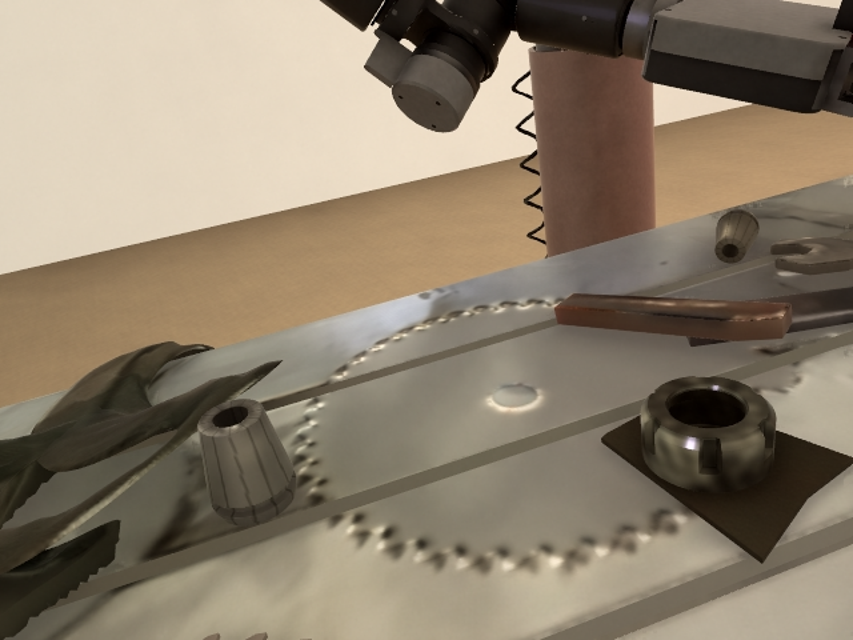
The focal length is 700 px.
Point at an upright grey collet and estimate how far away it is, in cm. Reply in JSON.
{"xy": [239, 494], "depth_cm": 25.6}
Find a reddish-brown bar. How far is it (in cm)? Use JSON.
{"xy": [680, 320], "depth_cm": 31.8}
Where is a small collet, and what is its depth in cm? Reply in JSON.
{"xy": [736, 227], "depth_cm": 39.3}
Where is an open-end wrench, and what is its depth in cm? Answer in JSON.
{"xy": [812, 258], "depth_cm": 36.2}
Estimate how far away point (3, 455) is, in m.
0.30
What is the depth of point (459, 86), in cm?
52.7
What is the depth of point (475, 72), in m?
0.54
